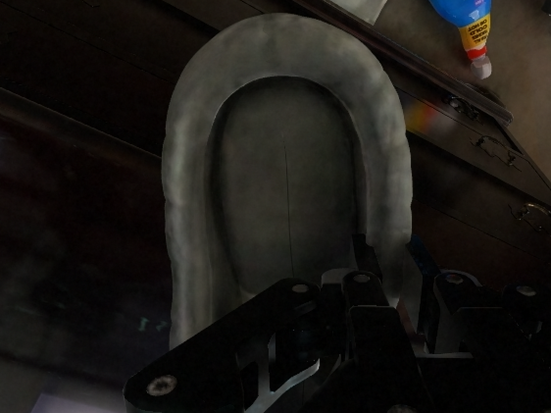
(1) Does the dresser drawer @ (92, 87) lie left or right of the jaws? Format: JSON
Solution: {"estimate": "left"}
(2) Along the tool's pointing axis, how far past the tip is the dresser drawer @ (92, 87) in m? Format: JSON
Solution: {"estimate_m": 0.125}
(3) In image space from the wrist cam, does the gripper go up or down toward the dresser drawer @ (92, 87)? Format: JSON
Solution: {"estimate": "up"}
